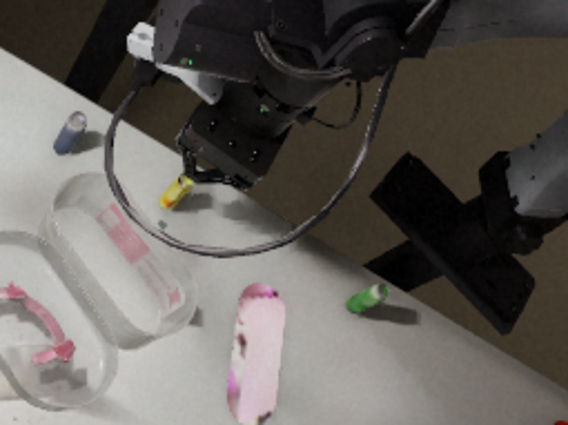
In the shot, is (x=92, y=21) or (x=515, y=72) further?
(x=515, y=72)

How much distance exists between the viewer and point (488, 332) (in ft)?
6.349

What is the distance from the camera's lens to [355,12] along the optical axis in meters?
0.425

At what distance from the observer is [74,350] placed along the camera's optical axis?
0.603 meters

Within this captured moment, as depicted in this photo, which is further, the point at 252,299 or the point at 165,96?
the point at 165,96

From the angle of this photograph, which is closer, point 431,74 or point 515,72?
point 431,74

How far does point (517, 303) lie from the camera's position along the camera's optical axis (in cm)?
87.3

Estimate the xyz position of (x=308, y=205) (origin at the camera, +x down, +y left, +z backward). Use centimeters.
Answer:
(-1.7, -5.6, -181.4)

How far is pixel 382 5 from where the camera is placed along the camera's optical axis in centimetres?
42.1

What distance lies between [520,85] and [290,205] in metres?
0.965

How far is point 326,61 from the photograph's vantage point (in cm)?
45.7

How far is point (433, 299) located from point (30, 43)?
107.7cm

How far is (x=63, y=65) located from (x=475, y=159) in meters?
1.116

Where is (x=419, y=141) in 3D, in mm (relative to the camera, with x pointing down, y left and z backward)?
(-188, -355, -2064)

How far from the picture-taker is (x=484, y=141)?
7.169ft

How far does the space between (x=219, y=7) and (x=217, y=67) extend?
0.154 feet

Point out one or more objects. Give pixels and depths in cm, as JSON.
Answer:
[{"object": "clear plastic container", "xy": [83, 290], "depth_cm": 61.0}, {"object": "pink oval slab", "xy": [252, 370], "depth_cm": 71.7}]

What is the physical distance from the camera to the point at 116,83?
1686 millimetres
